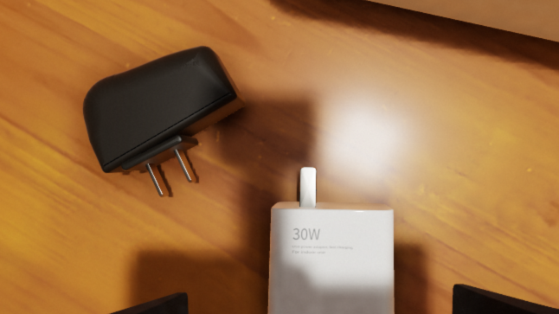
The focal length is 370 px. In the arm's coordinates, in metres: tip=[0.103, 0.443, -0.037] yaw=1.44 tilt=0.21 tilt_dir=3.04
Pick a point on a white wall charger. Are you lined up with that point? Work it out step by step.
White wall charger: at (337, 244)
Going straight down, the gripper lands at: (319, 279)
Error right in the image: about 0.006 m
Error up in the image: about 0.012 m
Image right, in the arm's axes = (cos(yaw), sin(yaw)) = (cos(1.44), sin(1.44)) = (0.130, 0.991)
Image up, in the arm's axes = (-sin(yaw), cos(yaw)) = (-0.991, 0.130)
Move = error right * image right + error up * image up = 0.006 * (0.130, 0.991) + 0.012 * (-0.991, 0.130) = (-0.011, 0.008) m
Goal = tip + move = (0.103, 0.443) + (-0.011, 0.008) = (0.092, 0.451) m
Distance to move = sqrt((-0.011)^2 + 0.008^2) = 0.014 m
Lined up (within 0.02 m)? 0.014 < 0.02, so yes
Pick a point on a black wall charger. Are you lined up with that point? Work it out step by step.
Black wall charger: at (189, 86)
Going straight down, the gripper lands at: (319, 279)
Error right in the image: about -0.053 m
Error up in the image: about 0.071 m
Image right, in the arm's axes = (cos(yaw), sin(yaw)) = (cos(1.44), sin(1.44)) = (0.130, 0.991)
Image up, in the arm's axes = (-sin(yaw), cos(yaw)) = (-0.991, 0.130)
Move = error right * image right + error up * image up = -0.053 * (0.130, 0.991) + 0.071 * (-0.991, 0.130) = (-0.077, -0.043) m
Goal = tip + move = (0.103, 0.443) + (-0.077, -0.043) = (0.026, 0.400) m
Distance to move = sqrt((-0.077)^2 + (-0.043)^2) = 0.088 m
Lined up (within 0.02 m)? 0.088 >= 0.02, so no
